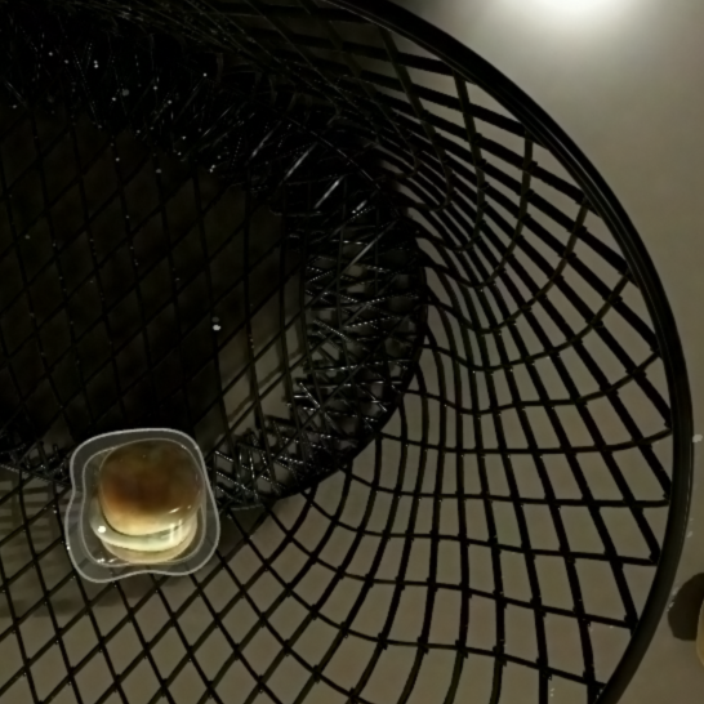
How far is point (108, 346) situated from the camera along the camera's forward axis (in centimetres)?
26.1

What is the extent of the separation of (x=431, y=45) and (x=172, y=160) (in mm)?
122

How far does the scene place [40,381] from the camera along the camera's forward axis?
263mm

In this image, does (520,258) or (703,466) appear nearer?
(520,258)

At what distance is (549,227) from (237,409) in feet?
0.29

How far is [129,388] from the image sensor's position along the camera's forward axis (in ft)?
0.87

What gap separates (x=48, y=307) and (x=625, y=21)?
147 millimetres

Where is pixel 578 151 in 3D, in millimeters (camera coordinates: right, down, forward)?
(29, -26, 144)

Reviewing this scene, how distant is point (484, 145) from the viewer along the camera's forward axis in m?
0.16

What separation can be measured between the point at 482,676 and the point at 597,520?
0.15m

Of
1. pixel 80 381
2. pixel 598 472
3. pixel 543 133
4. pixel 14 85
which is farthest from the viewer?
pixel 598 472

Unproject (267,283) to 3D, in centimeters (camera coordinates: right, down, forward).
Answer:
(-2.0, -1.6, 26.4)

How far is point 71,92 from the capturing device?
24.2 centimetres

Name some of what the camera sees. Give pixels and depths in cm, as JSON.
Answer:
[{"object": "hamburger toy", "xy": [174, 520], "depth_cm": 24.8}]

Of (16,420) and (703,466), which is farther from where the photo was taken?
(703,466)

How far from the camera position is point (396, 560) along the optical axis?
29.9 centimetres

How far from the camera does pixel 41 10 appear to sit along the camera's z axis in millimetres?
231

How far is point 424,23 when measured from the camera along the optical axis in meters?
0.14
